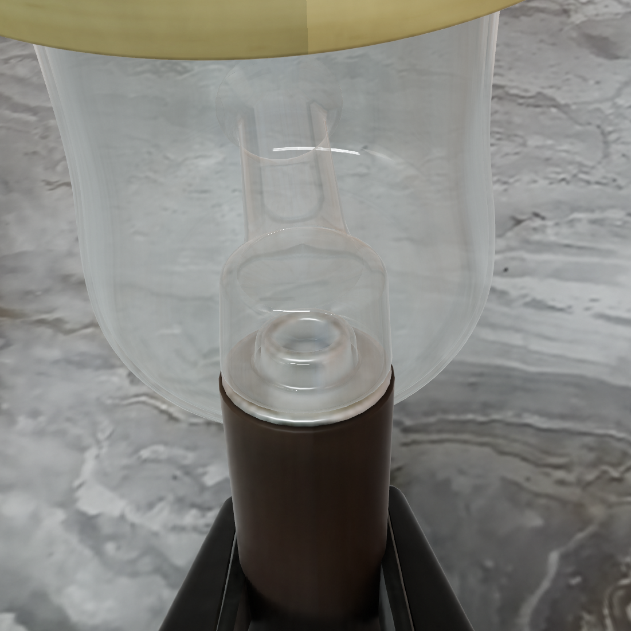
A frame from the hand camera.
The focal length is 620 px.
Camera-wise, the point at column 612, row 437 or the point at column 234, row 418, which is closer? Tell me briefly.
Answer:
the point at column 234, row 418
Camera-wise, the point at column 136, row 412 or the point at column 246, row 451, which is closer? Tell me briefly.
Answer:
the point at column 246, row 451
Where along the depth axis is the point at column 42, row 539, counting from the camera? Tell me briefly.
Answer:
14.4 cm, roughly.
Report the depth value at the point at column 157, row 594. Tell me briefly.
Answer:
13.7 cm from the camera.
